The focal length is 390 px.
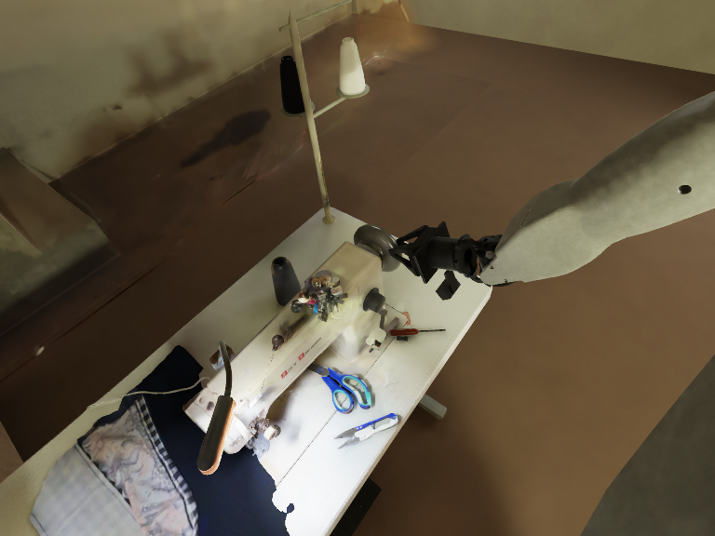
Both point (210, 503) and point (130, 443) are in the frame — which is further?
point (130, 443)

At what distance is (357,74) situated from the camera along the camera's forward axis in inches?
36.64

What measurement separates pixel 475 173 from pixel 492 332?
1176 mm

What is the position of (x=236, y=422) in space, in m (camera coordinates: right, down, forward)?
(-0.176, 0.223, 0.564)

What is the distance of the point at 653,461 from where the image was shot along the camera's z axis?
0.177 metres

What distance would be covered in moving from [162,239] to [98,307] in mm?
516

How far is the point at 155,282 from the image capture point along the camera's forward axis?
6.937ft

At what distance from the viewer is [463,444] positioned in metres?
1.455

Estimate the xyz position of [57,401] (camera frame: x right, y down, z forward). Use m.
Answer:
(-1.313, 0.584, 1.705)

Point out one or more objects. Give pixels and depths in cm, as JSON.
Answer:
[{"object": "blue handled scissors", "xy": [341, 380], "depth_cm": 81.5}, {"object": "white sewing machine", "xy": [258, 382], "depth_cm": 60.9}, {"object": "thread snips", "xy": [364, 435], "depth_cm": 74.7}, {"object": "dark tapered cylinder", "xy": [289, 279], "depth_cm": 90.7}]

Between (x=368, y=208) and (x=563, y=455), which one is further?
(x=368, y=208)

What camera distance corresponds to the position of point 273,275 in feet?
2.954

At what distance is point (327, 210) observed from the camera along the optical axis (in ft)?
3.686

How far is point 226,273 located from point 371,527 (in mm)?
1390

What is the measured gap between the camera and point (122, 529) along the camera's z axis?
681mm

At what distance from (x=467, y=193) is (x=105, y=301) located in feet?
6.963

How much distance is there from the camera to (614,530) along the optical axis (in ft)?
0.555

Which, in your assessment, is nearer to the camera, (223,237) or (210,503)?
(210,503)
